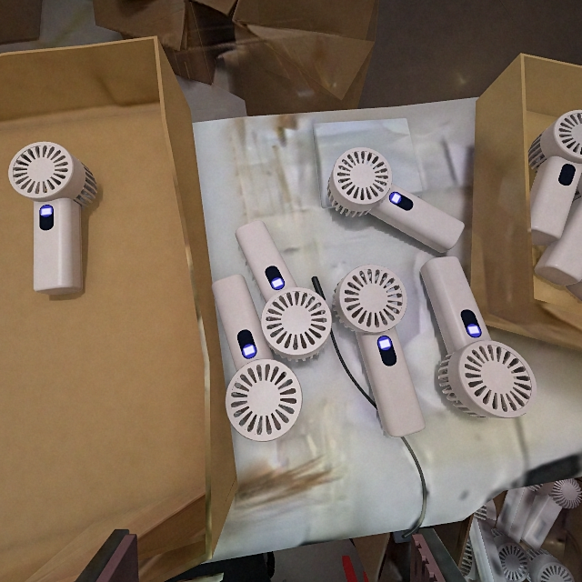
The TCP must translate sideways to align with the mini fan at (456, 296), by 15.6 cm to the right.
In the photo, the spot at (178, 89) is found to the left of the gripper.
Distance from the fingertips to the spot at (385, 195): 26.1 cm.
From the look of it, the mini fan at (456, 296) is 24.9 cm from the camera.
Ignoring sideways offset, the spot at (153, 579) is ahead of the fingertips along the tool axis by 5.2 cm.
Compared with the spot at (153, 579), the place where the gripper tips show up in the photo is higher.
